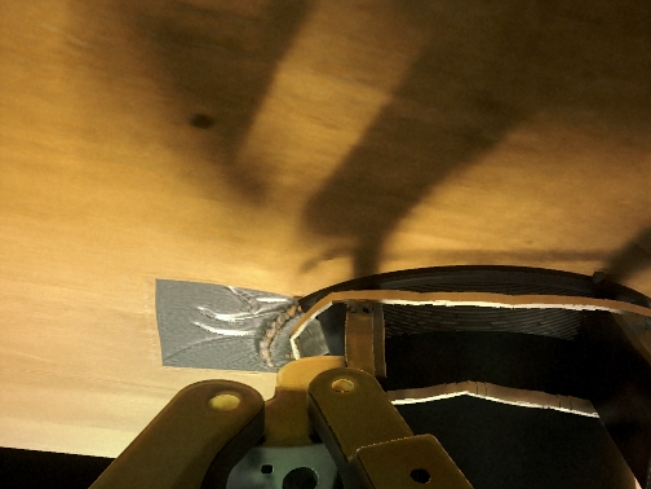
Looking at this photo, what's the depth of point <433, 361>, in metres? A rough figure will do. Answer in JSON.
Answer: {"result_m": 0.17}
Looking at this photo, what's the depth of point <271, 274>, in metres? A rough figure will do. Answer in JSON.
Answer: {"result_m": 0.17}
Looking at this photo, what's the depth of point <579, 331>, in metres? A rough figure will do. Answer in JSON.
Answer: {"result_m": 0.17}
